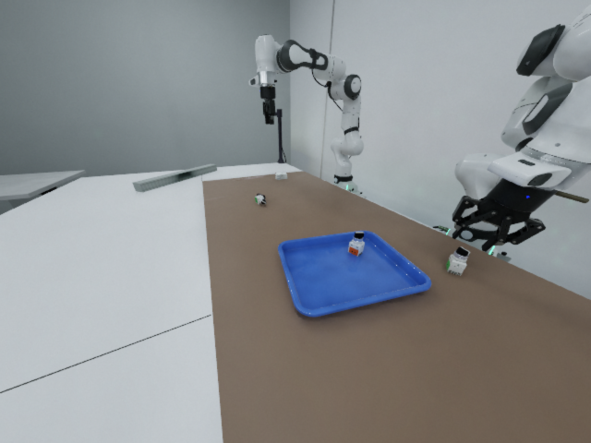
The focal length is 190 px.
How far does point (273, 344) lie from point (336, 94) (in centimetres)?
125.5

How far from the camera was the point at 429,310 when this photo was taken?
0.398m

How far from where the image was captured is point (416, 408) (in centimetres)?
26.0

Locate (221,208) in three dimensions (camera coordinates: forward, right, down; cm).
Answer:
(87.6, -34.8, -6.3)

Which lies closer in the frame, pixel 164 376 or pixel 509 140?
pixel 164 376

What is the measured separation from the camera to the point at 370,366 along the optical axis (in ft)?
0.998

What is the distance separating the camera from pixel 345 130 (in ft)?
3.867

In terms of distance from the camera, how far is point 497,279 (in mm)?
481

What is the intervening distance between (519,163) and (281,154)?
1.741 meters

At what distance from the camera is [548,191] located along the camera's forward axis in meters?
0.331

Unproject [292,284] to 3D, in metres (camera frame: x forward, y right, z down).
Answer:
(0.421, -0.007, 0.142)

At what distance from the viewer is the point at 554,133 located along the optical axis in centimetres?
30.1

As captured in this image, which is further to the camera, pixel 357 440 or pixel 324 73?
pixel 324 73

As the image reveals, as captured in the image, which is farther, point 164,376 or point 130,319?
point 130,319

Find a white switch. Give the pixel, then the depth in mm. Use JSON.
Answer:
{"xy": [460, 262], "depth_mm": 478}

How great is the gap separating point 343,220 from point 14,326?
0.874m

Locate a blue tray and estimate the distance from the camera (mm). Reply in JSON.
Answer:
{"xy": [372, 275], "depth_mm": 486}

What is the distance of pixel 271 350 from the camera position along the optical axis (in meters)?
0.326

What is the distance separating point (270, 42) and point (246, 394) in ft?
3.815
